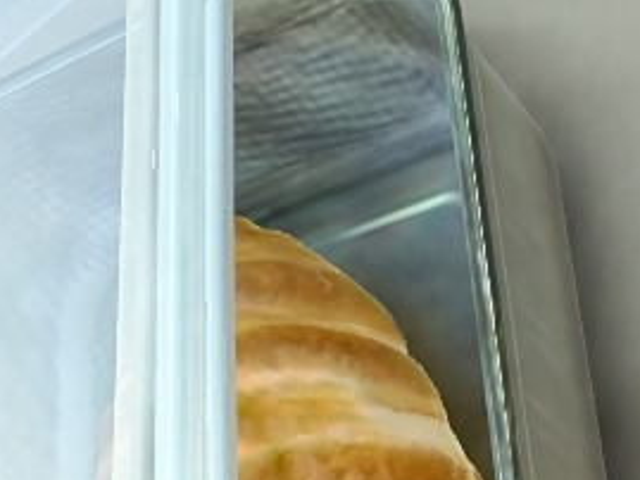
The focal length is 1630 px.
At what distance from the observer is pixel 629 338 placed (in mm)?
280

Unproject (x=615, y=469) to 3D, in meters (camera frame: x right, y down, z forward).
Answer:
(0.049, 0.038, 0.272)

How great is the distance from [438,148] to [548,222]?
0.146 ft

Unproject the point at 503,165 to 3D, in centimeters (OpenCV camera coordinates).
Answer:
(3.0, -1.2, 26.6)

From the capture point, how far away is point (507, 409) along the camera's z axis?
0.222 m

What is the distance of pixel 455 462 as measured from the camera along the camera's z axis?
266 millimetres

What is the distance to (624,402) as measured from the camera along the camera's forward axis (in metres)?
0.276

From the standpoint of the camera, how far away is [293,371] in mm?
269

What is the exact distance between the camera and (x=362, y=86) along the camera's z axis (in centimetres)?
31.1

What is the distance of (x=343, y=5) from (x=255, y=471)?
0.088 m

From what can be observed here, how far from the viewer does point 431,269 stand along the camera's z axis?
12.13 inches

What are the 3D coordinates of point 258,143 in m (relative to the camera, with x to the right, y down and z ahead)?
(-0.012, -0.019, 0.326)

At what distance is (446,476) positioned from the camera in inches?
10.32

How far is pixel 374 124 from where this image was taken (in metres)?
0.322
